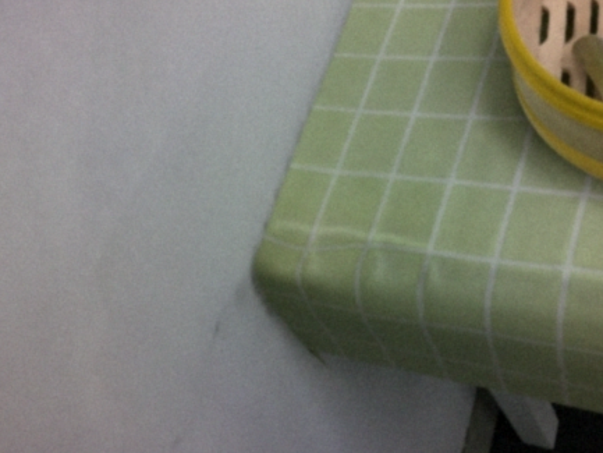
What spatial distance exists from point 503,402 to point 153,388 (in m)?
0.579

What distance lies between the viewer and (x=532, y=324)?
40.3cm

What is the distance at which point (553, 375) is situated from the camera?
43.4cm

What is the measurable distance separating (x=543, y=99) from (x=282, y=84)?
7.28 inches

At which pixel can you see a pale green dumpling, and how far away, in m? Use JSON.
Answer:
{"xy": [598, 60], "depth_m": 0.394}

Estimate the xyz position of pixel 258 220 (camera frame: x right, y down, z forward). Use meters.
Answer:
(-0.029, -0.004, 0.495)

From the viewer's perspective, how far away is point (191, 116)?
1.390ft

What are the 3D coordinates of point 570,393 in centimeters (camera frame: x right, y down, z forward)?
(16.5, 10.2, 44.7)

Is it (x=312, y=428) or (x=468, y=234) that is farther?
(x=312, y=428)

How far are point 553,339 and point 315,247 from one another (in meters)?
0.152

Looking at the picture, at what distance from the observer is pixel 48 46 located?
0.332 meters

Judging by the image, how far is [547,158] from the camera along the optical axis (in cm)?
43.1

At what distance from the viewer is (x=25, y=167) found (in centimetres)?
32.8

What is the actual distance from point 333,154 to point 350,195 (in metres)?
0.038

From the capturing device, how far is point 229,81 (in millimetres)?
451

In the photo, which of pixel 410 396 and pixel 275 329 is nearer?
pixel 275 329

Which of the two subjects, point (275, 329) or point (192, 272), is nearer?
point (192, 272)

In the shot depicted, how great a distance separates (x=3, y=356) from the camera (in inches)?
12.92
